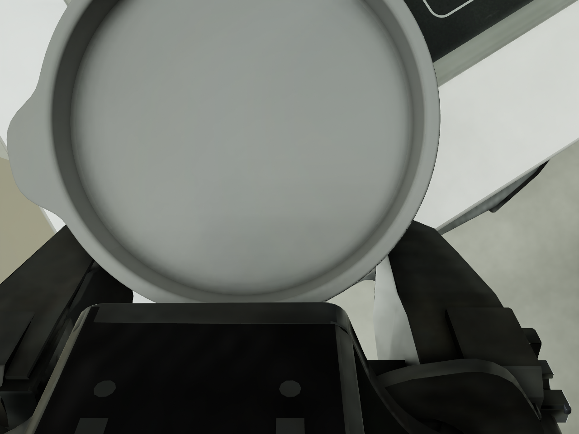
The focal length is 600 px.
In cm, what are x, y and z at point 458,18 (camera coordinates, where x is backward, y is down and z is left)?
(-21.5, -7.1, -6.0)

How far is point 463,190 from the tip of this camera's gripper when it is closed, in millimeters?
110

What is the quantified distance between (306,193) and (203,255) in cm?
2.1

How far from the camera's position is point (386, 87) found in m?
0.10

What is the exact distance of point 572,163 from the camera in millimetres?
908

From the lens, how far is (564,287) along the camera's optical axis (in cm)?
89.7

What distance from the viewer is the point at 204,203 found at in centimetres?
10.5

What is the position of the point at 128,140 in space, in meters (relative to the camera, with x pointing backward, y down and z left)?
(-0.105, -0.013, 0.028)

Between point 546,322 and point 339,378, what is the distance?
0.93 meters

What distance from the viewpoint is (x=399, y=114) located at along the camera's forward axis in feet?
0.34

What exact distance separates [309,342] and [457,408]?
1.22 inches

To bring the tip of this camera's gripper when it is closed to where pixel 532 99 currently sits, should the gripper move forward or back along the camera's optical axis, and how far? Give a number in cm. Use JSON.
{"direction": "forward", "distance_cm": 8.5}

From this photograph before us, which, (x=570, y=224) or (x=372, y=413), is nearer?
(x=372, y=413)

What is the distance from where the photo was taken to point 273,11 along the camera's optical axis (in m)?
0.10

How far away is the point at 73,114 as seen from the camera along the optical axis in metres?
0.10

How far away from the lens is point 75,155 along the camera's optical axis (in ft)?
0.34

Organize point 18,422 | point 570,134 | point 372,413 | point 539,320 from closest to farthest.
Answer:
1. point 372,413
2. point 18,422
3. point 570,134
4. point 539,320

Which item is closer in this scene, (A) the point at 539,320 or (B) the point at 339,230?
(B) the point at 339,230

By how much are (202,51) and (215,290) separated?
0.136ft

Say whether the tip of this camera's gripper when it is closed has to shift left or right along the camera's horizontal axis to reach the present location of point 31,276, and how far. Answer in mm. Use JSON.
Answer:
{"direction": "left", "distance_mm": 37}

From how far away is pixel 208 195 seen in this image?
105 mm

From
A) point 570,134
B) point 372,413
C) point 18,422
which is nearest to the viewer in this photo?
point 372,413

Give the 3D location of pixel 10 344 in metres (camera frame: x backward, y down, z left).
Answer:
(-0.088, 0.019, 0.041)

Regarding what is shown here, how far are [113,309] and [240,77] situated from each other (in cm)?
5.5

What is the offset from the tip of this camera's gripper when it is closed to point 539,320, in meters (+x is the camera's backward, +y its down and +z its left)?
(-0.760, 0.145, -0.379)

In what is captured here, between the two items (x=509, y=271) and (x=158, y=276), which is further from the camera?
(x=509, y=271)
